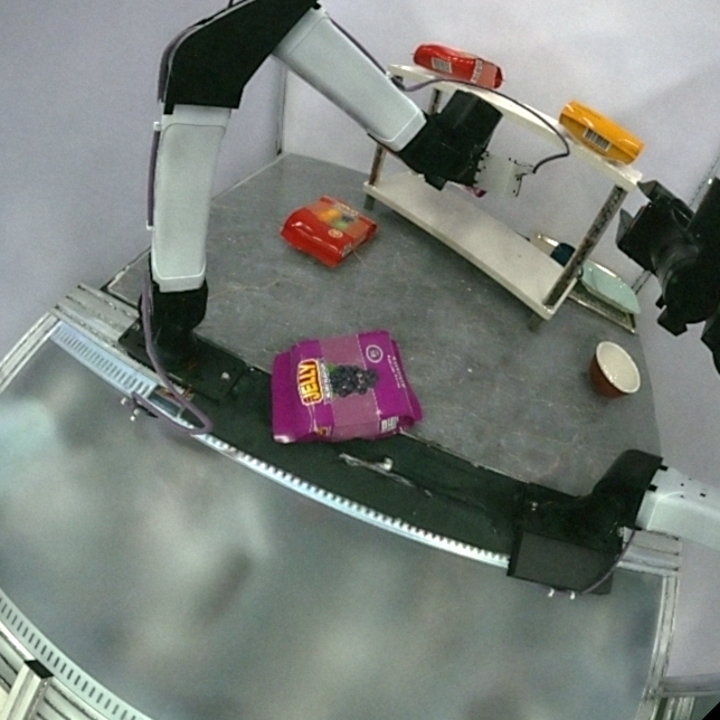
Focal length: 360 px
Question: Range to the red candy bag near (339, 226)?
A: 25.8 inches B: 54.1 inches
Answer: A

Question: At what distance from the camera does the purple candy bag near (380, 400) appear?
A: 17.2 inches B: 8.0 inches
Answer: A

Question: What depth would a depth sensor at the camera report for the surface at (198, 622)?
A: 21.9 inches B: 11.5 inches
Answer: B

Question: Would the orange candy bag near (610, 141) be more than 32 inches from the camera in this shot?
A: No B: Yes
Answer: A

Question: Estimate how far from the lens the round bowl near (605, 380) is.
A: 21.4 inches B: 35.3 inches
Answer: A

Question: Along the camera's depth axis, how much farther is the light green dish near (604, 282) than the surface at (718, 225)?
A: 26.4 inches B: 12.3 inches
Answer: A

